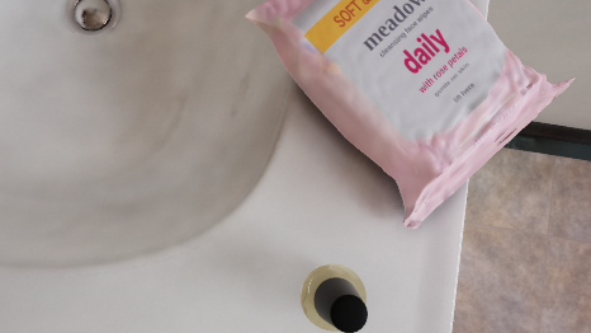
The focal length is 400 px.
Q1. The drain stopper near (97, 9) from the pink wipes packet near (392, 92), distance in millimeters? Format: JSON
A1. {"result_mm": 317}

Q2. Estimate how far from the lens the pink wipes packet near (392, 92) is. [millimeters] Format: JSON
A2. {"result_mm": 208}

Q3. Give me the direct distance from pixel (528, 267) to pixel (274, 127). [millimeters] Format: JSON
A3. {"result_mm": 1073}

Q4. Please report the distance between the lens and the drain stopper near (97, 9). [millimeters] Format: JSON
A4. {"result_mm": 384}

